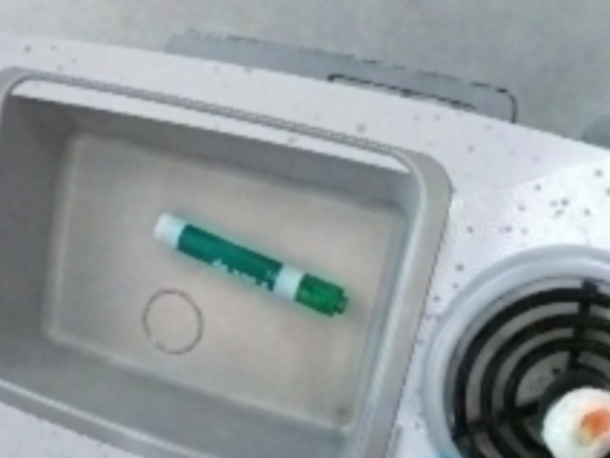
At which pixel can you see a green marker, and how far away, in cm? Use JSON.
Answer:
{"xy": [231, 257], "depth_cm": 39.2}

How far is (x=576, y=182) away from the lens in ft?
0.977

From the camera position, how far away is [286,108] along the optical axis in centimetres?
32.6

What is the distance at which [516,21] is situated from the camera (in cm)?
86.3

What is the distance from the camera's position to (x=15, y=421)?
0.381m

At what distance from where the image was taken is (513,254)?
30.8 cm

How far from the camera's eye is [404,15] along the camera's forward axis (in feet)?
2.940

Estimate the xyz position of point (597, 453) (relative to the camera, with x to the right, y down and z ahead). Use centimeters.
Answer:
(12.0, 9.2, 26.2)

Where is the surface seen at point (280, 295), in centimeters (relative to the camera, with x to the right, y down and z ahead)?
(-1.4, 3.7, 39.3)

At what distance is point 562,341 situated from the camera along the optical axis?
0.945 ft

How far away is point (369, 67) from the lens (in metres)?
0.444
